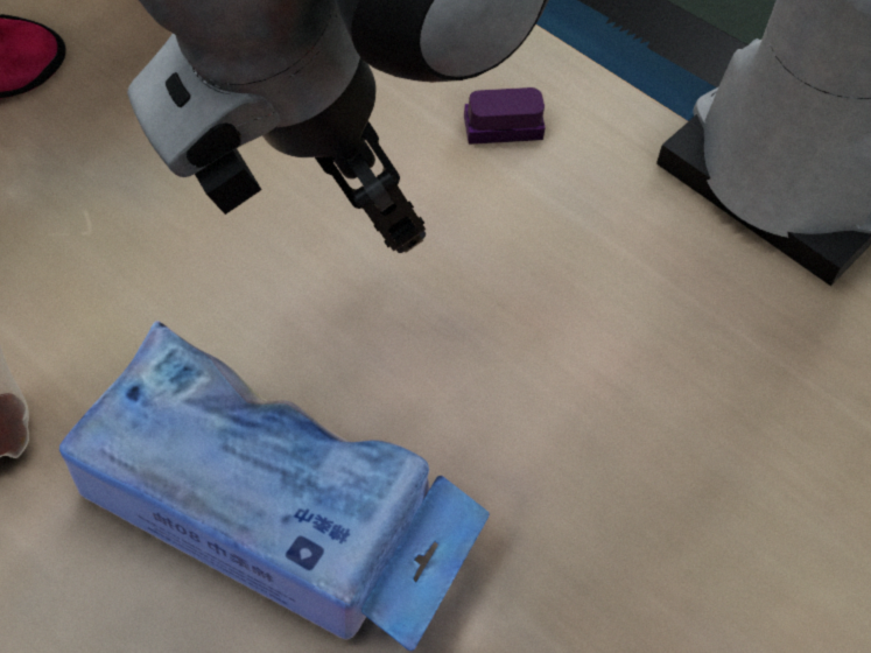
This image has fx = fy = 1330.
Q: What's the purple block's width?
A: 4.3 centimeters
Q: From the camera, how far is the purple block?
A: 106.7 centimeters
